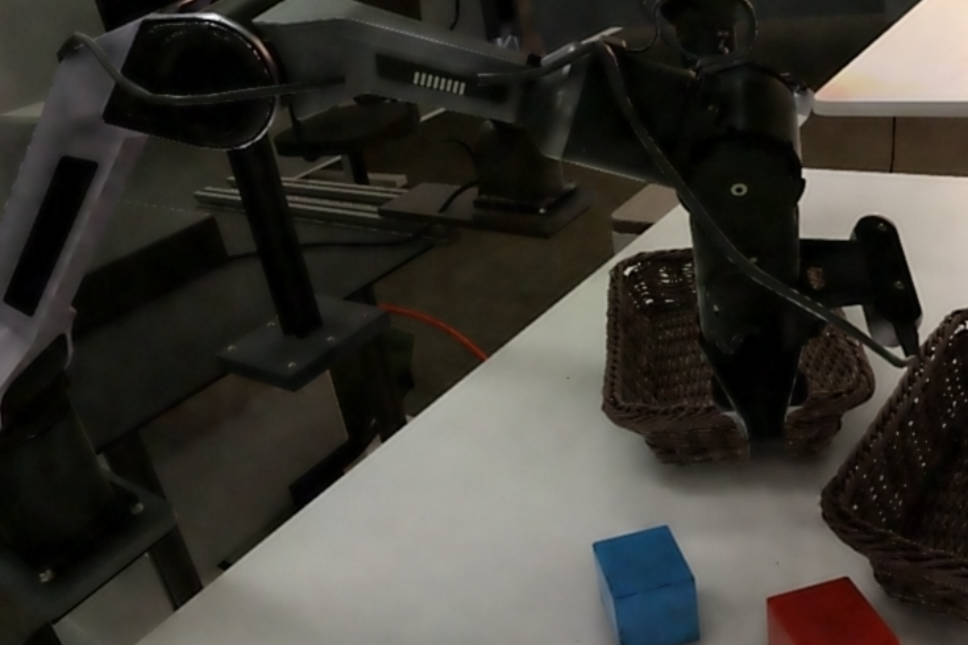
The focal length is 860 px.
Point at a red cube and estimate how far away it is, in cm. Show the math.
Pixel: (838, 623)
Edge pixels: (767, 644), (900, 644)
Size in pixels = 900 - 767 = 133 px
Actual size ≈ 7.3 cm
Distance = focal length * actual size / size in pixels = 860 * 7.3 / 133 = 47.2 cm
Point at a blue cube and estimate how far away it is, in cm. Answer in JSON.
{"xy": [649, 565], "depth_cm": 51.2}
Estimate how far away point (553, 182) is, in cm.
99.0
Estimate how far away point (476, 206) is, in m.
1.038
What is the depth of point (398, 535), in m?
0.651
